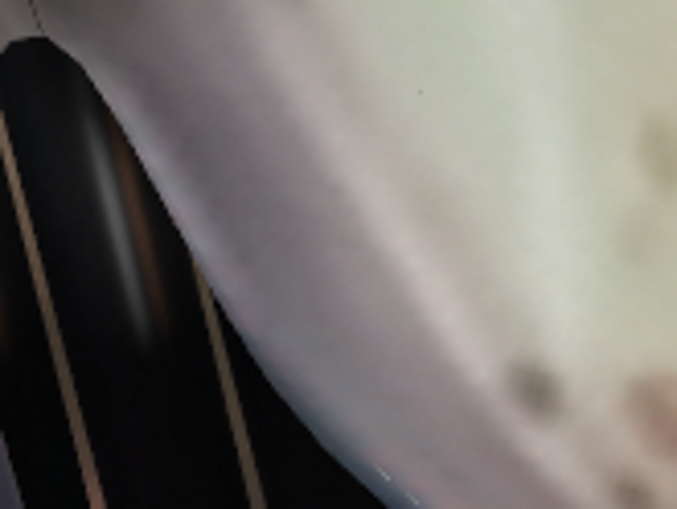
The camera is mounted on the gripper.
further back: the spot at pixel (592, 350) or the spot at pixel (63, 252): spot at pixel (63, 252)
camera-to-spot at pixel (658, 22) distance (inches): 2.7
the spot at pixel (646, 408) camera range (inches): 2.8
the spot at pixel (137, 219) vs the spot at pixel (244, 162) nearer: spot at pixel (244, 162)
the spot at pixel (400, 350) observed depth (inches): 2.7
